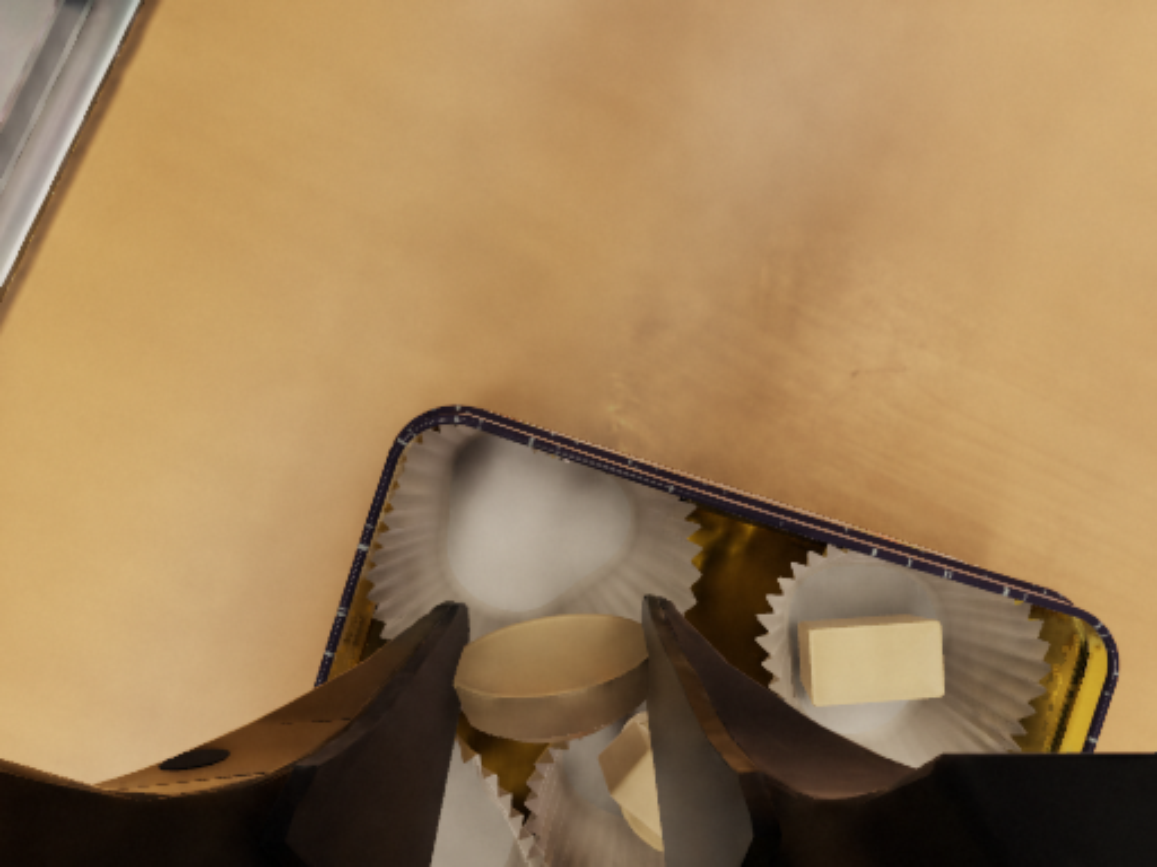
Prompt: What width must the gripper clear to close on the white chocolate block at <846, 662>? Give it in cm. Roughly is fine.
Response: about 2 centimetres

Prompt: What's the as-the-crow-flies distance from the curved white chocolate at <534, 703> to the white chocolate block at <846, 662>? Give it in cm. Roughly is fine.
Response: about 10 centimetres

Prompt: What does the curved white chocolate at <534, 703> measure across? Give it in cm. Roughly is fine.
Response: about 4 centimetres

